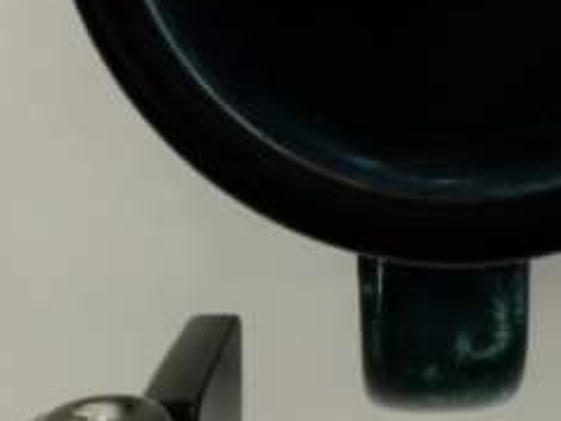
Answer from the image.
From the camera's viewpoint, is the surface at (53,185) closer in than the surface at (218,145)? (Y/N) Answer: N
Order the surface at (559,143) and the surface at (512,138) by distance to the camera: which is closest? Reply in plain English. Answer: That would be the surface at (559,143).
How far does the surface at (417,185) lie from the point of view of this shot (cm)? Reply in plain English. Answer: Its depth is about 14.9 cm.
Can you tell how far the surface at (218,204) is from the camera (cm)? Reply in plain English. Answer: The camera is 23.4 cm from the surface at (218,204).
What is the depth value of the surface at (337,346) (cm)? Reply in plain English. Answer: Looks like 23.6 cm.
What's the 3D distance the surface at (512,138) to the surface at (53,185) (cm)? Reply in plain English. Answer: Just about 10.2 cm.
